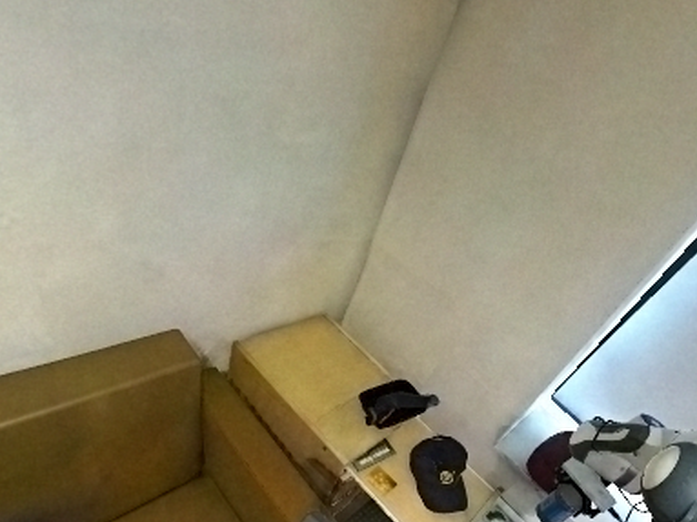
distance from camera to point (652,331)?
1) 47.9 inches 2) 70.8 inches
1
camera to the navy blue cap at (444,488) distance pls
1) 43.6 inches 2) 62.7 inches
1
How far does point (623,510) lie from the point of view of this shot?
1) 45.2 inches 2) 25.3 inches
1
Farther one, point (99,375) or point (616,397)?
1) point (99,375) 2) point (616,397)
2
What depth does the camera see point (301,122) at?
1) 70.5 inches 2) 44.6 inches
2
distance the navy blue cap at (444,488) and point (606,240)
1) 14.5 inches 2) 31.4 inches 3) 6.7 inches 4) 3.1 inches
2
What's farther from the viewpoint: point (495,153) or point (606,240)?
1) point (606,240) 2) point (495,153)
2
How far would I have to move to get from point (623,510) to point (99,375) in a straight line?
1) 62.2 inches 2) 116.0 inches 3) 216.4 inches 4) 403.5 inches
1
